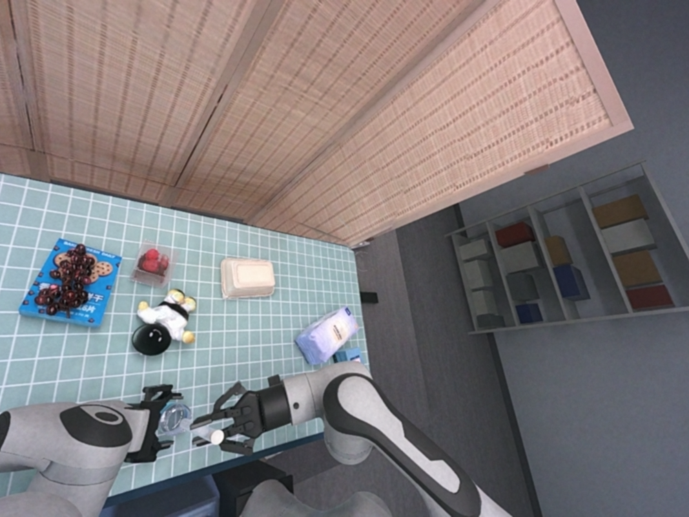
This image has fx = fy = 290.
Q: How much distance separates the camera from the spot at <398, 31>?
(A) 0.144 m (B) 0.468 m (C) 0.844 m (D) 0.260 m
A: (C)
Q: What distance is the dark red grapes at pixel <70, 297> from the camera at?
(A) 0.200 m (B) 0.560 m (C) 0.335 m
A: (B)
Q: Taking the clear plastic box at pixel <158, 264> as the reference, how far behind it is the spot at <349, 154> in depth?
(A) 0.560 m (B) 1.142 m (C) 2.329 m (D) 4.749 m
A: (A)
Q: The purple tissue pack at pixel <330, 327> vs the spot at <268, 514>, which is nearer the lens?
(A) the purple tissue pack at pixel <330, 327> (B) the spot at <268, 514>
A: (B)
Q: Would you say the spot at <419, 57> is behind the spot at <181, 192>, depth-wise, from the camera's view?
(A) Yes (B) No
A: (B)
